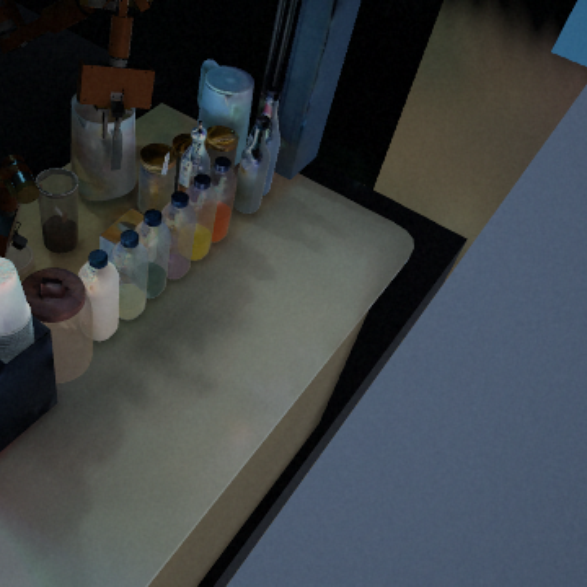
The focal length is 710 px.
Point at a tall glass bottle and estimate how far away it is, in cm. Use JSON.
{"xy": [248, 178], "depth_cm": 178.6}
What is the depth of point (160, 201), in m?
1.784
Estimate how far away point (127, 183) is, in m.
1.840
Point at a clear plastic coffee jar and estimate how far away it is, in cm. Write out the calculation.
Position in the image: (52, 212)
Opposite edges: (57, 168), (57, 252)
Apparent span = 252 - 168 = 84 px
True span ≈ 20.3 cm
Distance from the camera = focal length × true span / apparent span = 710 × 20.3 / 84 = 171.6 cm
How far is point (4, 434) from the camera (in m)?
1.331
